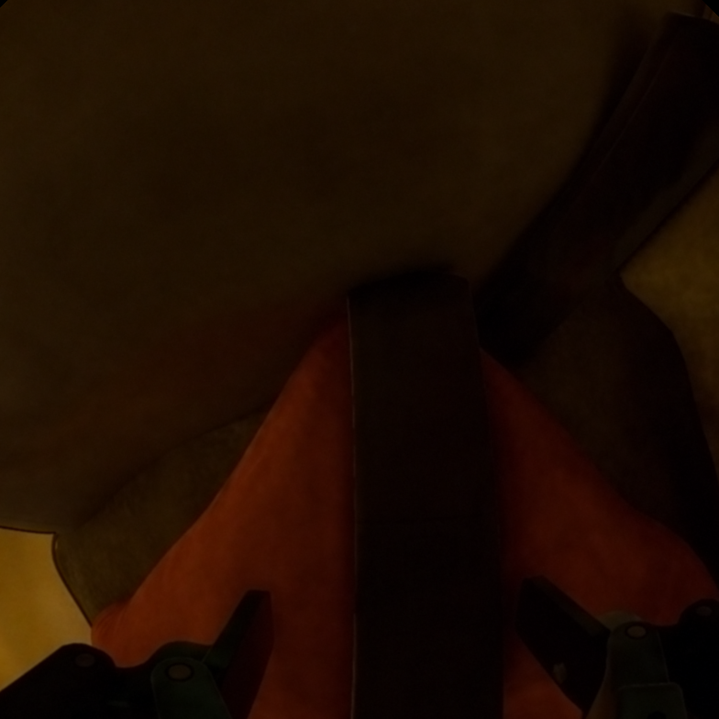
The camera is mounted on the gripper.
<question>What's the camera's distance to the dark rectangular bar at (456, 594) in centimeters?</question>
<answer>Approximately 8.5 cm.</answer>
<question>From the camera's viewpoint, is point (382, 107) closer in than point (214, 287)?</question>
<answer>Yep</answer>
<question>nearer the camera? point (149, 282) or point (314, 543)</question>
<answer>Point (149, 282) is closer to the camera.</answer>
